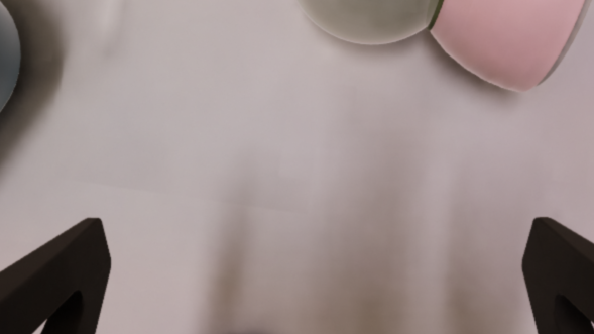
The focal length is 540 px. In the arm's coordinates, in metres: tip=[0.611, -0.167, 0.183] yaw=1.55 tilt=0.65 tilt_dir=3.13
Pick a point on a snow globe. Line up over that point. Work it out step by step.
Snow globe: pixel (489, 16)
Where the gripper would land: (310, 202)
Error right in the picture ~ 0.065 m
Error up in the picture ~ 0.071 m
Picture right, in the arm's axes = (cos(yaw), sin(yaw)) = (cos(1.55), sin(1.55)) = (0.021, 1.000)
Picture up, in the arm's axes = (-sin(yaw), cos(yaw)) = (-1.000, 0.021)
Move = error right * picture right + error up * picture up = 0.065 * (0.021, 1.000) + 0.071 * (-1.000, 0.021) = (-0.070, 0.066) m
New position = tip + move = (0.611, -0.167) + (-0.070, 0.066) = (0.541, -0.101) m
Length of the move = sqrt((-0.070)**2 + 0.066**2) = 0.096 m
Lined up already (within 0.02 m)? 0.096 >= 0.02, so no
